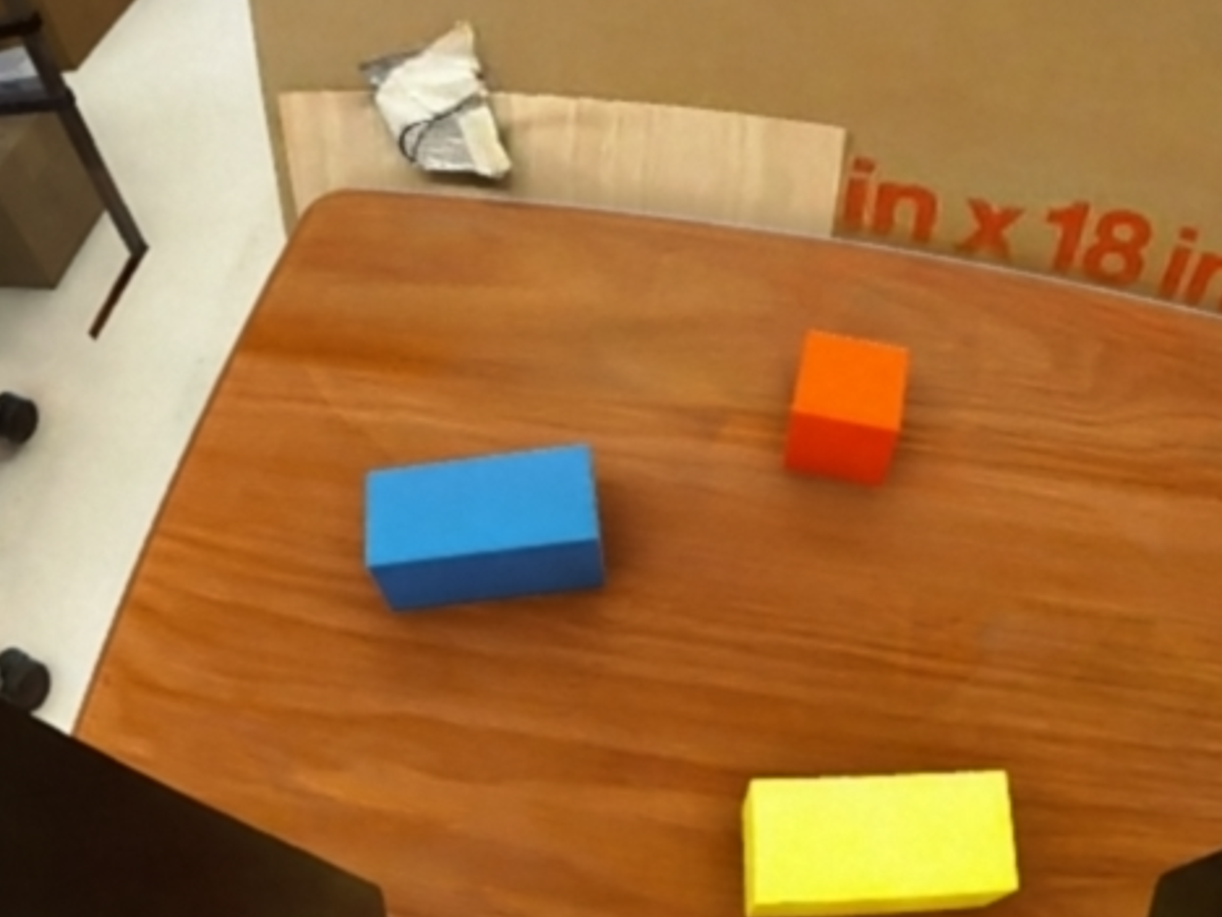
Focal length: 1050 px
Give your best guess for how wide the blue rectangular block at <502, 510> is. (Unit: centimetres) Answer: A gripper closing on the blue rectangular block at <502, 510> needs an opening of about 3.8 cm.
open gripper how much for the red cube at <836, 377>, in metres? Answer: Width-wise, the red cube at <836, 377> comes in at 0.029 m.
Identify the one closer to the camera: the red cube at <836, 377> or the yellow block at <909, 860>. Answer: Of the red cube at <836, 377> and the yellow block at <909, 860>, the camera is closer to the yellow block.
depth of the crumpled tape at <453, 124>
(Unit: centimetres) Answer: The distance between the lens and the crumpled tape at <453, 124> is 35.3 cm.
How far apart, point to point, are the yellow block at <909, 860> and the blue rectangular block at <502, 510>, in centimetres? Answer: The distance of the yellow block at <909, 860> from the blue rectangular block at <502, 510> is about 13.1 cm.
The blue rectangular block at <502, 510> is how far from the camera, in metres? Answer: The blue rectangular block at <502, 510> sits 0.264 m from the camera.
